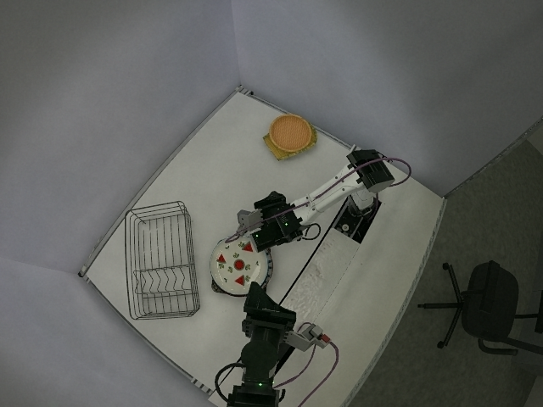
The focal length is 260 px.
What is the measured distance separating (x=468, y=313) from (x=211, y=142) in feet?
5.312

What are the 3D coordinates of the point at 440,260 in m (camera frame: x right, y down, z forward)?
(1.276, 0.432, 1.636)

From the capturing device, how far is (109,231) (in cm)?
96.4

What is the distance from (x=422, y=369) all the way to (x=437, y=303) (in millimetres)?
501

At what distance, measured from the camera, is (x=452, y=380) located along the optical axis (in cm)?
130.0

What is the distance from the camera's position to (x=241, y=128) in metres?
1.114

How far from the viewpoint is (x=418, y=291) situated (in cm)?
156.6

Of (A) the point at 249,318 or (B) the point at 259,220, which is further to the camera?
(B) the point at 259,220

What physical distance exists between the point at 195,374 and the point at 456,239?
6.552 feet

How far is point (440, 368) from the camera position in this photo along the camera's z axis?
4.423ft

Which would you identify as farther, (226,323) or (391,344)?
(391,344)

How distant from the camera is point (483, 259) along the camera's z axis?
5.321ft

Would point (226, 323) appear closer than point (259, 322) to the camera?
No

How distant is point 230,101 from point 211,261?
0.760 metres

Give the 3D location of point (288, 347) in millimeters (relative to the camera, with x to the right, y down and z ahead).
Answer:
(59, 491, 791)

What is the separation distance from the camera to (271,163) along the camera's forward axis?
41.39 inches

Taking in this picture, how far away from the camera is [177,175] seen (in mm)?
1036
